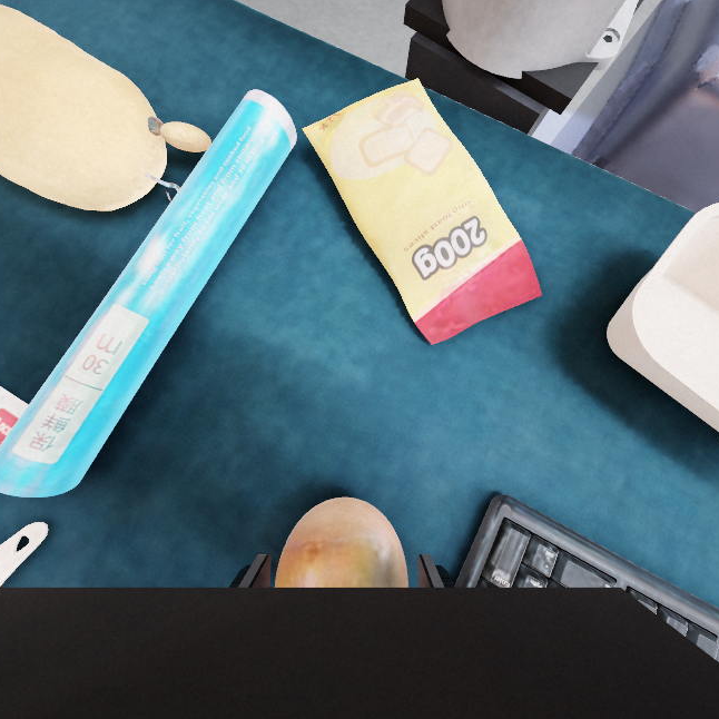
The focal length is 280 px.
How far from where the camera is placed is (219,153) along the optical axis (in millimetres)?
184

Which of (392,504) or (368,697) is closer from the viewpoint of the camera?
(368,697)

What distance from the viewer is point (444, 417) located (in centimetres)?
21.0

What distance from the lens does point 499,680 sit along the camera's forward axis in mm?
28

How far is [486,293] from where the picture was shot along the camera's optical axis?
0.208 metres

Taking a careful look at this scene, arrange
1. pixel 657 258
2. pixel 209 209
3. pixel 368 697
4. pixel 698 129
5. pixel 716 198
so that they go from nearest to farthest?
pixel 368 697, pixel 209 209, pixel 657 258, pixel 698 129, pixel 716 198

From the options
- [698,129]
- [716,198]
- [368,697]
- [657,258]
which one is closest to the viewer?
[368,697]

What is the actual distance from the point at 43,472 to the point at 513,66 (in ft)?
1.480

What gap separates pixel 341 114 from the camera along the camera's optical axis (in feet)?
0.660

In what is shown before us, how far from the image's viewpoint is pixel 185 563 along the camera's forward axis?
20.0 centimetres

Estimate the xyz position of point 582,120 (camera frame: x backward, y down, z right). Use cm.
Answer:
(-39.3, -35.3, 32.6)

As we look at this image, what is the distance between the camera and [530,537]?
0.615 ft

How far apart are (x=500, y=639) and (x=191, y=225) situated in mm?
229

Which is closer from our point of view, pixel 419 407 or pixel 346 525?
pixel 346 525

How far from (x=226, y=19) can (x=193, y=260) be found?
0.260m

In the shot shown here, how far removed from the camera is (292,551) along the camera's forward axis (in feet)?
0.509

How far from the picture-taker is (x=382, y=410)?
21.0cm

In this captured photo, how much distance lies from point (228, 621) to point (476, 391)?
20.5 centimetres

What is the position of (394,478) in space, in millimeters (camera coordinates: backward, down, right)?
(-206, 83, 24)

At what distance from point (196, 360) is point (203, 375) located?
13mm

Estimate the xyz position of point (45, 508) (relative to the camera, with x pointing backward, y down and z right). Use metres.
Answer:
(-0.203, 0.102, -0.222)

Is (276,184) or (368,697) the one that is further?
(276,184)

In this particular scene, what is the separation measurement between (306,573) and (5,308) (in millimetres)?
300
